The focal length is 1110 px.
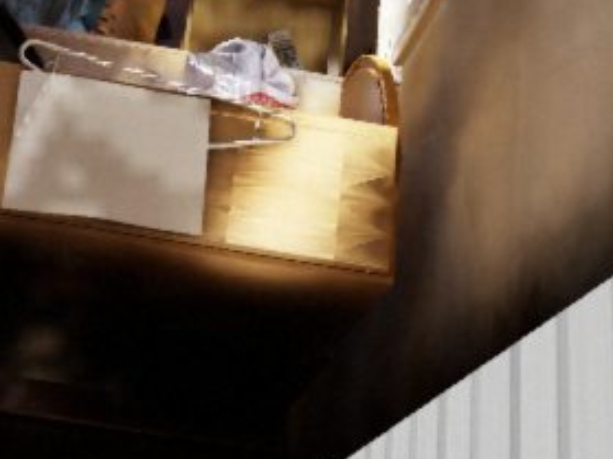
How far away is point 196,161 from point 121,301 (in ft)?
1.109

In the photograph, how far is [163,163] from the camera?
1.567 meters

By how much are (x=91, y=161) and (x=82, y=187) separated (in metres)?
0.042

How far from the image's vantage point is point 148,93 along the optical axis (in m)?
1.606

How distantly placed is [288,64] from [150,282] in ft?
2.653

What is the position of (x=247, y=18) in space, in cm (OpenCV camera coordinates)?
(-12.7, -45.5, 238.9)

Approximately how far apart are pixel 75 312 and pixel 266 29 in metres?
0.830

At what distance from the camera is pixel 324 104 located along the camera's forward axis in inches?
85.00

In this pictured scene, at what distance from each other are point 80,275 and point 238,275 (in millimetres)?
256

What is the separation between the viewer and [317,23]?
2423mm

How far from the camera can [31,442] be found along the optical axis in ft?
8.378

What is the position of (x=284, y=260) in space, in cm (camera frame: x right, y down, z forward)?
(-3.2, 4.3, 158.6)

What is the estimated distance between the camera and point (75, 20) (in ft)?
7.334

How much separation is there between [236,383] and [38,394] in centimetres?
62.4

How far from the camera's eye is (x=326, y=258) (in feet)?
5.179

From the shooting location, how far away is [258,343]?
194.0 centimetres

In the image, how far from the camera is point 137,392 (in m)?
2.375

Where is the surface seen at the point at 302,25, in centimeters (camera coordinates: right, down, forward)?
(-1.0, -44.3, 241.2)
